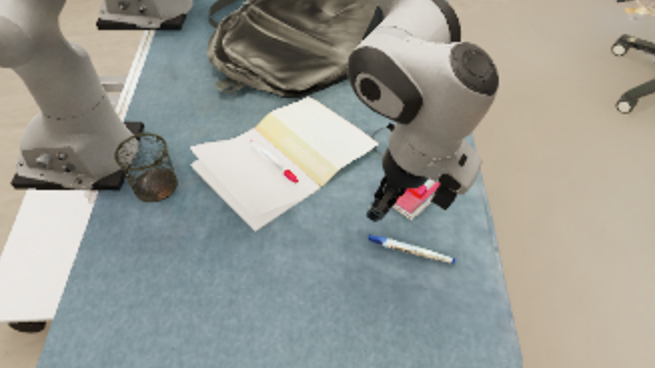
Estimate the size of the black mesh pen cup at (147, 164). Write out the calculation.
Physical span ≈ 12.6 cm
Endpoints: (133, 136), (165, 199)
Span in the image = √((165 - 133)² + (199 - 136)²) = 71 px
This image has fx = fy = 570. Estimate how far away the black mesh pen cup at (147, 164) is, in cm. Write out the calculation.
Depth = focal length × physical span / span in the image = 570 × 12.6 / 71 = 101.2 cm
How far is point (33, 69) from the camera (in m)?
0.853
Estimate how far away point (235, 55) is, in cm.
123.5
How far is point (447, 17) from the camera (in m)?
0.734
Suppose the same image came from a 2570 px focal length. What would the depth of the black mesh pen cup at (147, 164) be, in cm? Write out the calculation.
Depth = focal length × physical span / span in the image = 2570 × 12.6 / 71 = 456.1 cm
